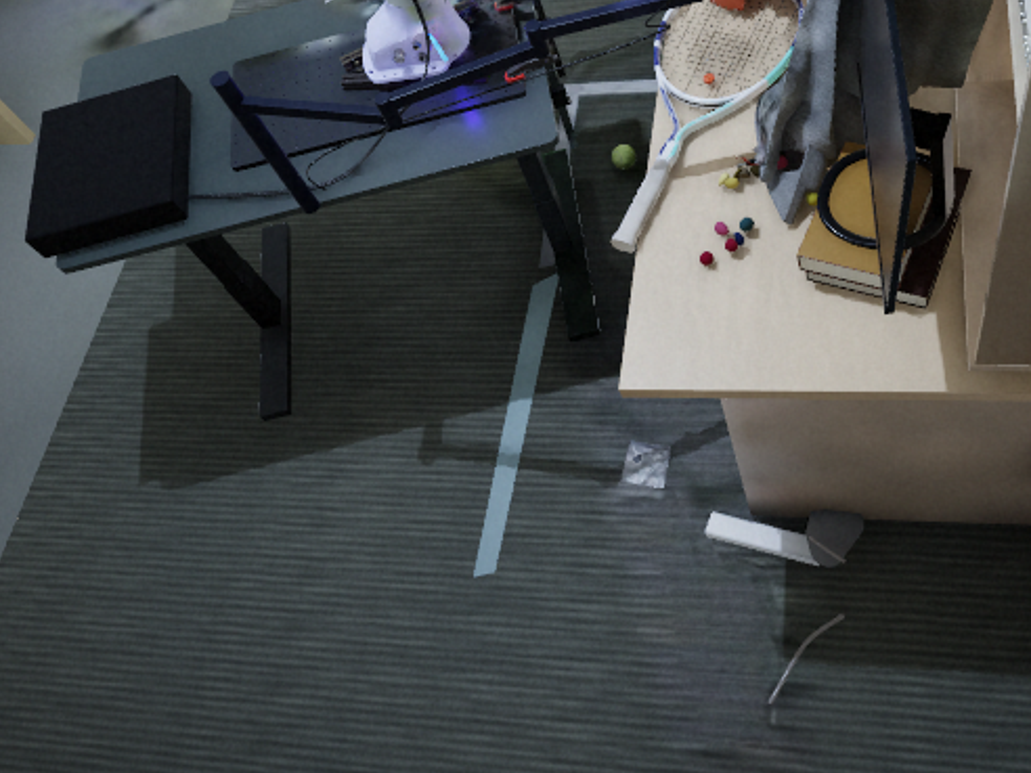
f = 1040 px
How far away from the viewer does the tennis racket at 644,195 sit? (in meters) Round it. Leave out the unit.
1.8
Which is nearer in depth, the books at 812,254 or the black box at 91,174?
books
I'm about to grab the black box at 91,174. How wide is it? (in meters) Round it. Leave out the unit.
0.3
